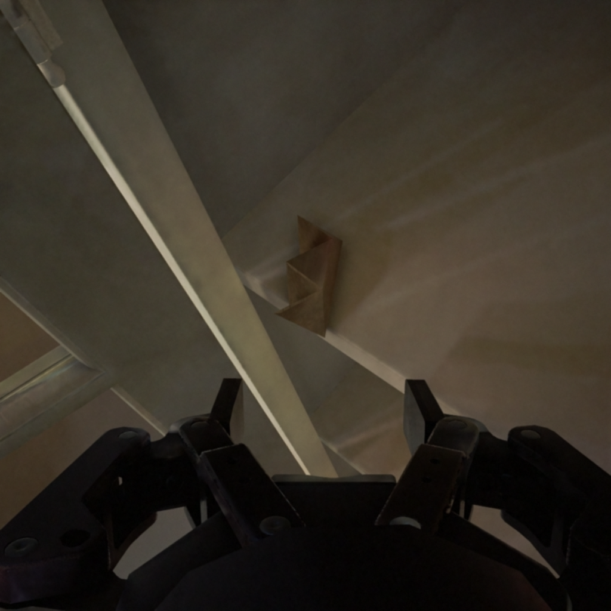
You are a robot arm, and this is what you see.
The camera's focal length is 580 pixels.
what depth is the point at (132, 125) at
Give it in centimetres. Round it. 23
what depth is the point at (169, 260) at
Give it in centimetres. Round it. 30
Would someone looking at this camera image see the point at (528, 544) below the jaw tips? yes
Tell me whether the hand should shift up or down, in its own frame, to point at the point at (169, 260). up
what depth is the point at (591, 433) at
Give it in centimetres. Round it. 24
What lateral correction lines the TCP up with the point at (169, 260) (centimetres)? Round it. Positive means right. -8
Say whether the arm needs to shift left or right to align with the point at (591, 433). right
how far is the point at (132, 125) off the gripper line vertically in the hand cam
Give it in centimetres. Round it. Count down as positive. -10
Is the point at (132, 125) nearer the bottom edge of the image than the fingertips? no
